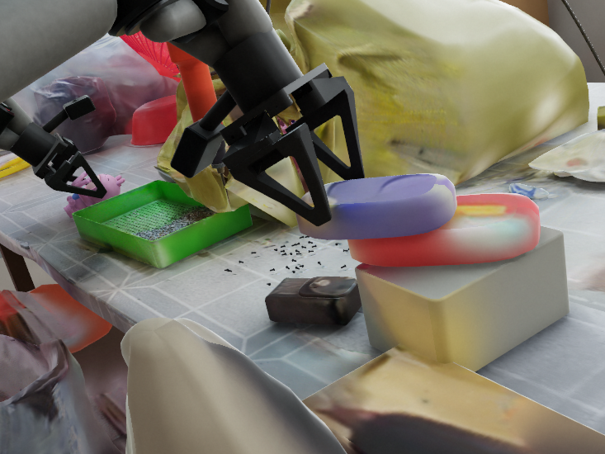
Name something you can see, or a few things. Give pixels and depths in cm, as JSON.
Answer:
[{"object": "grey box", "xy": [489, 299], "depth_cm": 52.7}, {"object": "purple rounded block", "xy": [424, 214], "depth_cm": 53.3}, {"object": "red rounded block", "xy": [470, 223], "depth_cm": 54.2}]

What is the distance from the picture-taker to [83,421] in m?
1.416

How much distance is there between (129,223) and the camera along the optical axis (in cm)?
104.4

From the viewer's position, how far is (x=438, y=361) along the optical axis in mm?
521

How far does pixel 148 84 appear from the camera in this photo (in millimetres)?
1835

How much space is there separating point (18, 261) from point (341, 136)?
1664mm

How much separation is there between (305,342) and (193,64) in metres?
0.344

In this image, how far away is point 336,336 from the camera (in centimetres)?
63.3

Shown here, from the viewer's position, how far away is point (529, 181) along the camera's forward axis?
88.7 centimetres

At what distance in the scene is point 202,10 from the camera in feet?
1.681

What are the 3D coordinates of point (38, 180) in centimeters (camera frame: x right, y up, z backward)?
(-54.0, 9.5, -148.4)

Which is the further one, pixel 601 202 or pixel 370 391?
pixel 601 202

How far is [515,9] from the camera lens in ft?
3.561

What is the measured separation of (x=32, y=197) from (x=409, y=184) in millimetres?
985

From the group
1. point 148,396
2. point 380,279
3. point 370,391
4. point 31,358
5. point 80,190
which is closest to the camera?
point 148,396

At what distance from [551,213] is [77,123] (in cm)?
111.7

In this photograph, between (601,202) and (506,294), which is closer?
(506,294)

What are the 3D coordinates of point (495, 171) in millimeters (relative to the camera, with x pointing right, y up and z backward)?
(257, 74, -947)
